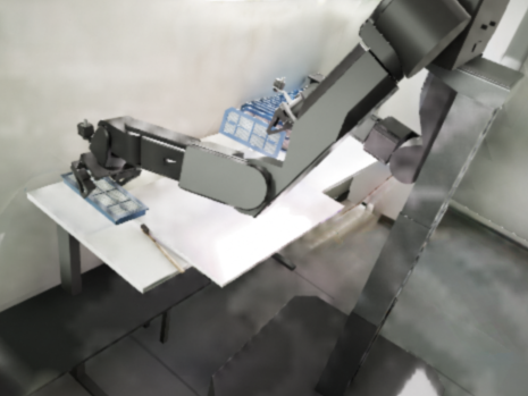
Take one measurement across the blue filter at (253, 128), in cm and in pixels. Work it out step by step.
Real size ≈ 8.7 cm
Edges: (245, 146), (258, 119)
Apparent size = √((258 - 245)² + (146 - 119)²) = 30 px
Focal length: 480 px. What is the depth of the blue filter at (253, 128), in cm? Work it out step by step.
Depth = focal length × real size / apparent size = 480 × 8.7 / 30 = 139.2 cm
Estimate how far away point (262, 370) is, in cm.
148.0
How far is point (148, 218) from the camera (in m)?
1.118
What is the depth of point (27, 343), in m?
1.183
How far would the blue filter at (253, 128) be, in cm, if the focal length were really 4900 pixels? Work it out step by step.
Depth = focal length × real size / apparent size = 4900 × 8.7 / 30 = 1421.0 cm
